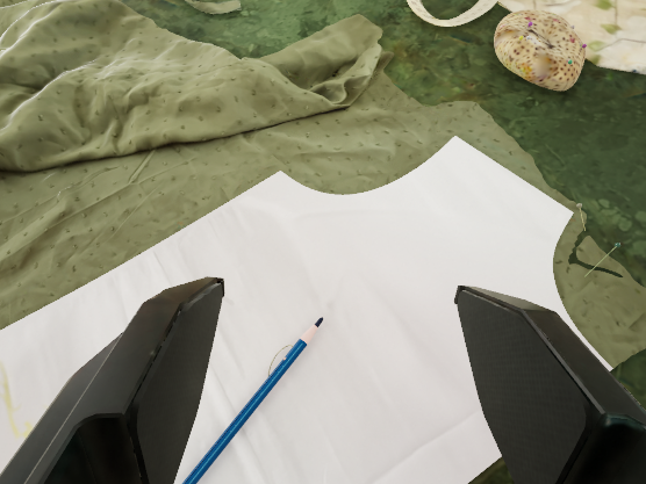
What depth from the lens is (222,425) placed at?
0.252 metres

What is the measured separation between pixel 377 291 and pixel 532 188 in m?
0.159

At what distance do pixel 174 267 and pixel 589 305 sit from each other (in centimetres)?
30.6

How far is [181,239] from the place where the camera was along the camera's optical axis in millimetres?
309

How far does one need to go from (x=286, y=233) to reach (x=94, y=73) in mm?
234

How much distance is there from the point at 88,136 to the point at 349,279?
0.259m

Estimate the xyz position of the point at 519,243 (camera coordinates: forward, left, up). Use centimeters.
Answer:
(30.2, -15.2, -0.1)

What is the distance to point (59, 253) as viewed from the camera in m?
0.308

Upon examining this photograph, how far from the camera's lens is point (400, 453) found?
24.2 centimetres

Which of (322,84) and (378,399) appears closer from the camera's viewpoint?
(378,399)

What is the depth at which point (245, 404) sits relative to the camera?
257 mm

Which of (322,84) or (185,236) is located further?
(322,84)

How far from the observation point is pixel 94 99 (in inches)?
13.77

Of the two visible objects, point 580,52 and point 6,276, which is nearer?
point 6,276

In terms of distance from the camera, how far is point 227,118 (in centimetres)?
35.5

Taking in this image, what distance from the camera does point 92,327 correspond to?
281mm

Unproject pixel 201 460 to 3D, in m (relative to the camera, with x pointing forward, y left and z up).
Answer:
(0.239, 0.073, -0.132)

